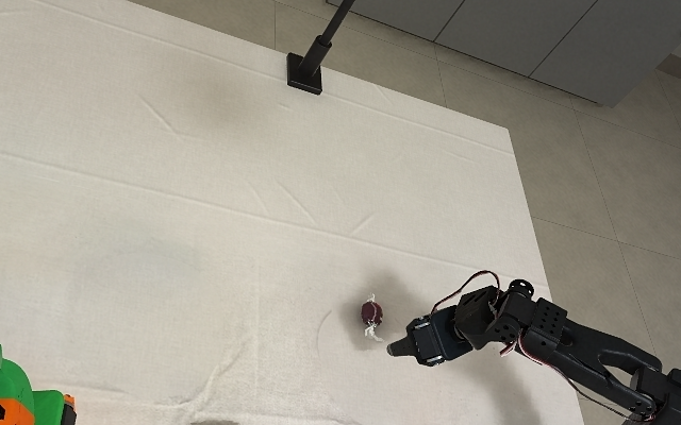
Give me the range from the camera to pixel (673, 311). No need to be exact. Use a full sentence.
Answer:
The distance from the camera to pixel (673, 311) comes out to 252 cm.
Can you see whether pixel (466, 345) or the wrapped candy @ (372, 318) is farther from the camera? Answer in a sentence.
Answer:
Between pixel (466, 345) and the wrapped candy @ (372, 318), the object deeper in the scene is the wrapped candy @ (372, 318).
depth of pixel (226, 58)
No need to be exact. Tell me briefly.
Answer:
The camera is separated from pixel (226, 58) by 107 cm.
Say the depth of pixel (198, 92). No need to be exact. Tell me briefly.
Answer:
The camera sees pixel (198, 92) at a depth of 101 cm.
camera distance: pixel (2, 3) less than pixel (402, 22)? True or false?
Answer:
true
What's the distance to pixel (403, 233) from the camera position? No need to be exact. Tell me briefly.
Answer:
The distance between the lens and pixel (403, 233) is 104 cm.
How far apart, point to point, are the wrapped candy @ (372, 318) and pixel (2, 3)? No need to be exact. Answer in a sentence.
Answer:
The Euclidean distance from the wrapped candy @ (372, 318) to pixel (2, 3) measures 57 cm.
